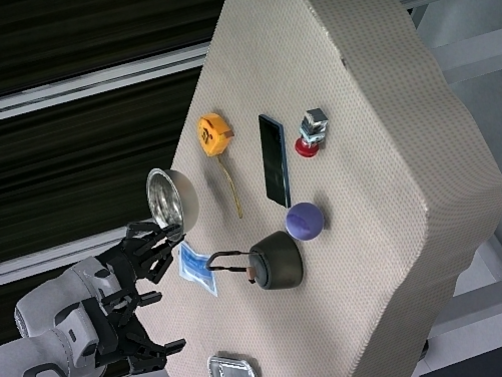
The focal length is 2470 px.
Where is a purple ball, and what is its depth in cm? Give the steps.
Position in the image: (307, 224)
Edge pixels: (285, 221), (323, 221)
Span in the image = 323 - 285 = 38 px
Actual span: about 6.3 cm
Depth = focal length * actual span / span in the image = 2470 * 6.3 / 38 = 409.5 cm
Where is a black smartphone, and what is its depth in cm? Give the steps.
Position in the image: (279, 166)
Edge pixels: (270, 117), (279, 204)
Span in the image = sqrt((279 - 270)^2 + (204 - 117)^2) = 87 px
Actual span: about 15.8 cm
Depth = focal length * actual span / span in the image = 2470 * 15.8 / 87 = 448.6 cm
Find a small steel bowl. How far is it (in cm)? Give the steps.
Position in the image: (173, 192)
Edge pixels: (163, 170), (184, 233)
Span in the image = sqrt((184 - 163)^2 + (233 - 170)^2) = 66 px
Actual span: about 12.0 cm
Depth = focal length * actual span / span in the image = 2470 * 12.0 / 66 = 449.1 cm
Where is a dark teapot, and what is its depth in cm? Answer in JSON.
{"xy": [287, 260], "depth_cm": 425.8}
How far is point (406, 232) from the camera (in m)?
3.915
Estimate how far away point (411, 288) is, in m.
4.042
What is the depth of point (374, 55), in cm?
397.5
